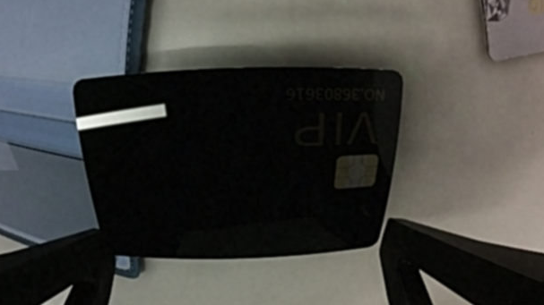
the blue card holder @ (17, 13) left-right relation to gripper - left
the silver grey gift card @ (517, 11) left-right relation to gripper - right
hand-cam up/down offset from the tool axis to the silver grey gift card @ (517, 11) - up by 8.7 centimetres
the silver grey gift card @ (517, 11) forward distance from tips along the approach axis - 1.6 centimetres
the blue card holder vertical displacement from fingertip boresight, wrist camera - up by 7.7 centimetres
approach-axis distance from the gripper tips to the blue card holder - 2.0 centimetres
